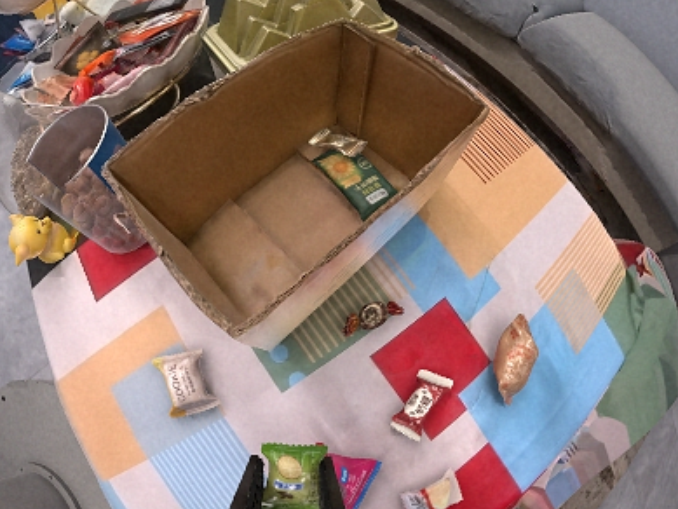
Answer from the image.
The TCP must translate sideways to align with the dark green cracker packet @ [361, 171], by 66 millimeters to the right.
In the pointing direction, the distance still to close between the jaws and the dark green cracker packet @ [361, 171] is 164 millimeters.
The brown twist wrapped candy @ [380, 312] is at a depth of 285 millimeters.
Moving straight along its axis, the tool tip reaches the level of the brown cardboard box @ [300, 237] after 165 millimeters.
